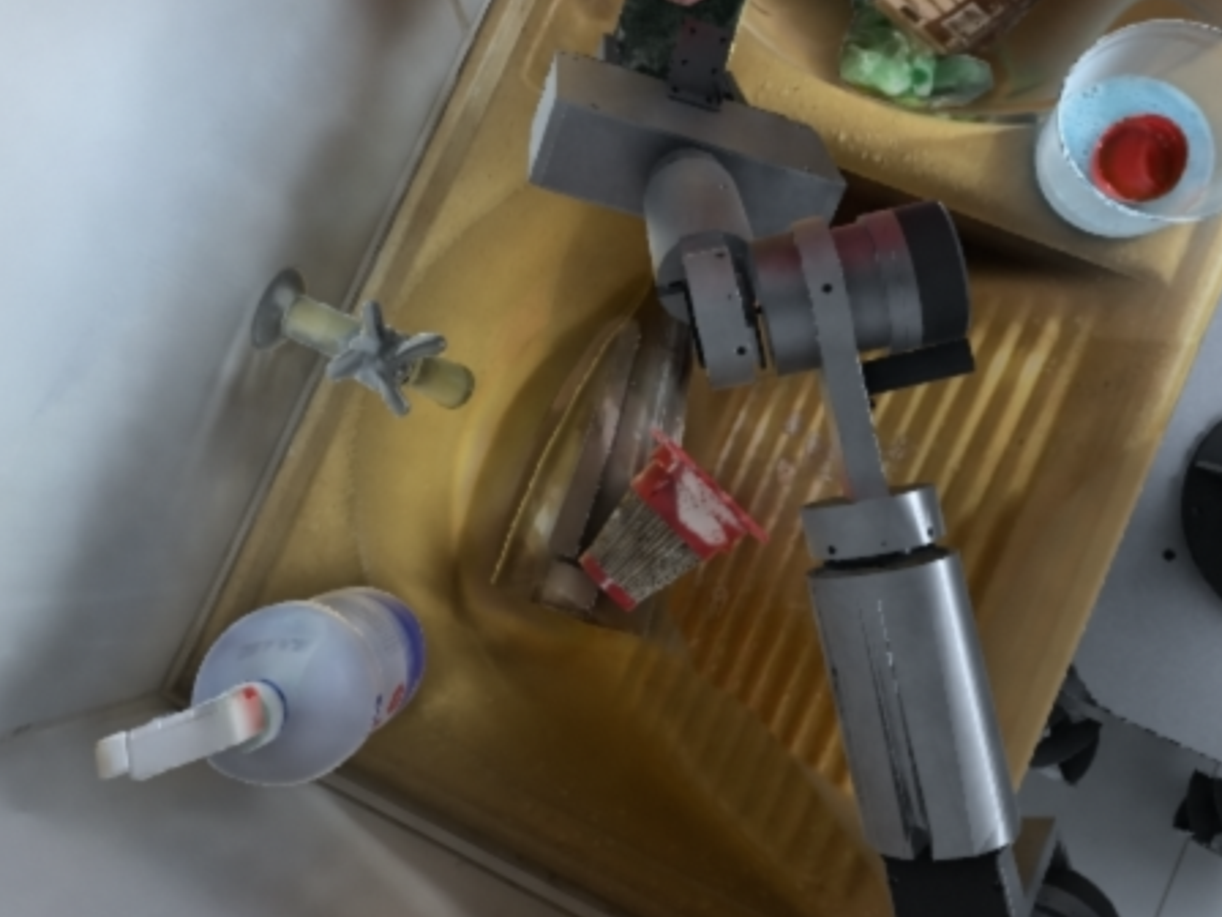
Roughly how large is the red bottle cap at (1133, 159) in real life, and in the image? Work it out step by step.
Real size ≈ 5.4 cm
Opposite edges: (1091, 159), (1189, 159)
Apparent size = 1189 − 1091 = 98 px
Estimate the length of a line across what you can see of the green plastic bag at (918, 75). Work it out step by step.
Real size ≈ 10.2 cm
Opposite edges: (848, 31), (965, 104)
Apparent size = √((965 − 848)² + (104 − 31)²) = 138 px
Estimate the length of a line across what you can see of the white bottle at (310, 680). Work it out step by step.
Real size ≈ 8.2 cm
Opposite edges: (290, 600), (332, 769)
Apparent size = √((332 − 290)² + (769 − 600)²) = 174 px
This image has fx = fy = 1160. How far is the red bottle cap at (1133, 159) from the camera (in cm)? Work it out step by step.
Depth = focal length × real size ÷ apparent size = 1160 × 5.4 ÷ 98 = 63.9 cm
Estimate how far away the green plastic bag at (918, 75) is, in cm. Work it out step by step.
Depth = focal length × real size ÷ apparent size = 1160 × 10.2 ÷ 138 = 85.7 cm
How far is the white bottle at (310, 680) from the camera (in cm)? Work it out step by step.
Depth = focal length × real size ÷ apparent size = 1160 × 8.2 ÷ 174 = 54.7 cm
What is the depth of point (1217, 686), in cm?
113.9
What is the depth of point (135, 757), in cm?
46.5
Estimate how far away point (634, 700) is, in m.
0.816
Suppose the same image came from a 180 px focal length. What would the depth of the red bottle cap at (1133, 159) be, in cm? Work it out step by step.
Depth = focal length × real size ÷ apparent size = 180 × 5.4 ÷ 98 = 9.9 cm
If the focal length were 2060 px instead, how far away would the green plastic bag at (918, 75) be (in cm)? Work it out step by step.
Depth = focal length × real size ÷ apparent size = 2060 × 10.2 ÷ 138 = 152.3 cm
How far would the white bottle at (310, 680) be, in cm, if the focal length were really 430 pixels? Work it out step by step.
Depth = focal length × real size ÷ apparent size = 430 × 8.2 ÷ 174 = 20.3 cm
